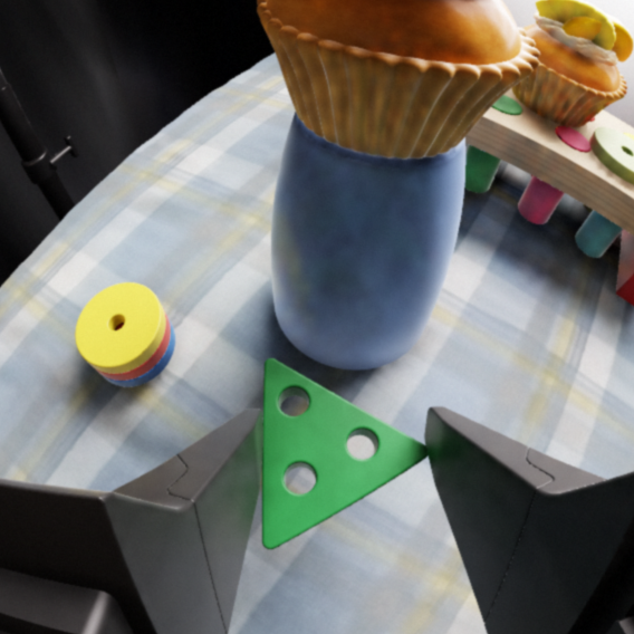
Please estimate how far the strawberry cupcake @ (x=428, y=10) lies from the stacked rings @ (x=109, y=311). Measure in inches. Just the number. 6.6
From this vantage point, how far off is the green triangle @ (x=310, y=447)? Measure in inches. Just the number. 4.2
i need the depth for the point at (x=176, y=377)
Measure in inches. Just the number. 7.3
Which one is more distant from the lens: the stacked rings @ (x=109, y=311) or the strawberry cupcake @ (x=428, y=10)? stacked rings
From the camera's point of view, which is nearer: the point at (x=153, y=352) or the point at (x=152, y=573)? point at (x=152, y=573)
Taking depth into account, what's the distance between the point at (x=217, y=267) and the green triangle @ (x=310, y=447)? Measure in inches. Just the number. 5.3
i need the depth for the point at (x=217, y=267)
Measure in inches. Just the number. 8.5
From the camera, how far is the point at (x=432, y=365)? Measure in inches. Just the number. 7.5
